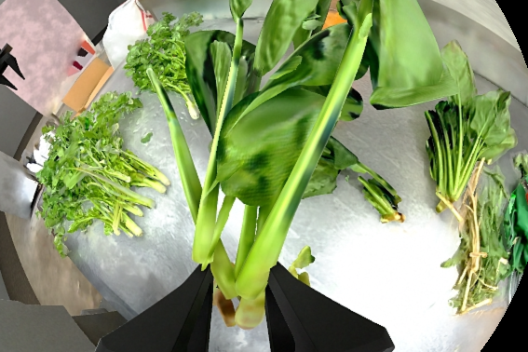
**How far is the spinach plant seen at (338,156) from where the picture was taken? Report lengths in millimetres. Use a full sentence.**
The z-distance from the camera to the spinach plant seen at (338,156) is 182 mm.

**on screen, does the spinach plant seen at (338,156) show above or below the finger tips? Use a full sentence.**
The spinach plant seen at (338,156) appears above the finger tips in the 2D image.

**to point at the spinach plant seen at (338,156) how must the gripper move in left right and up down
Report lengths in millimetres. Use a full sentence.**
To aim the arm at the spinach plant seen at (338,156), jog it 96 mm to the right and 33 mm up.

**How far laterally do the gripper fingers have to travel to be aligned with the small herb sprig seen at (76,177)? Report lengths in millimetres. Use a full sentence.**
The horizontal offset in the image from the tool tip to the small herb sprig seen at (76,177) is 223 mm to the left.

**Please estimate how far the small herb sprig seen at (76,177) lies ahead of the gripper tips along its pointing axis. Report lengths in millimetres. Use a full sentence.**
The fingertips would draw even with the small herb sprig seen at (76,177) after a forward move of 144 mm.

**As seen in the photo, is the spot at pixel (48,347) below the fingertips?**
Yes.

